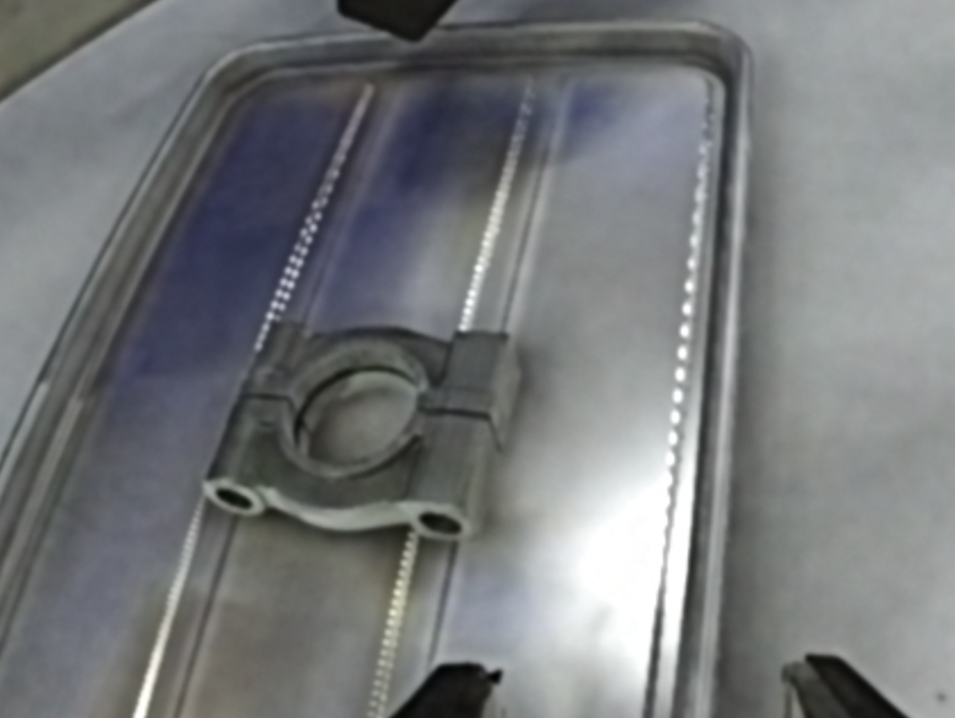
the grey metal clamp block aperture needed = 5.2 centimetres
